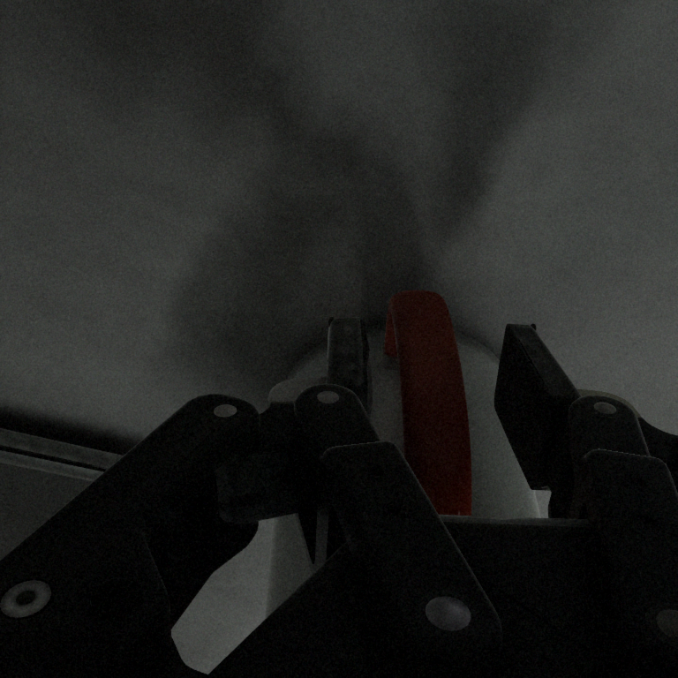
The additional distance from the camera to the point at (37,282), beyond the point at (354,508), is 116 mm.
In the real scene, the point at (71,276) and the point at (531,62) are separated by 140 mm, point to point.
The point at (246,457) has a depth from the camera of 118 mm.
The distance between the lens and the point at (531,62) is 157 mm.
In camera coordinates, the point at (221,487) has a depth of 118 mm.
The camera depth at the point at (71,276) is 205 mm.
The z-distance from the camera to the point at (402,617) is 73 mm.
